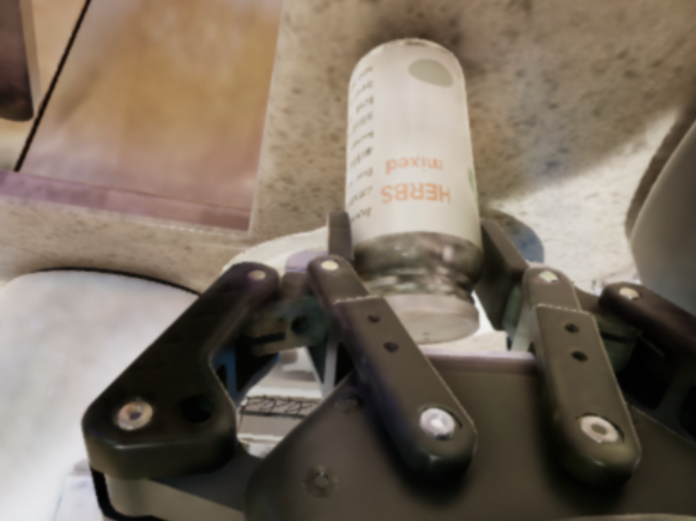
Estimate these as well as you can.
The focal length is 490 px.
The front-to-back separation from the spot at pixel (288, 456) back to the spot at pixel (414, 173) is 0.074 metres.
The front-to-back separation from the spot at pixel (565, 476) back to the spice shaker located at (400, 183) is 0.072 metres.
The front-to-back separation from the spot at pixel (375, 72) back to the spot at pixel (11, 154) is 0.196 metres.
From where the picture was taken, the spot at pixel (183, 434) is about 0.077 metres away.
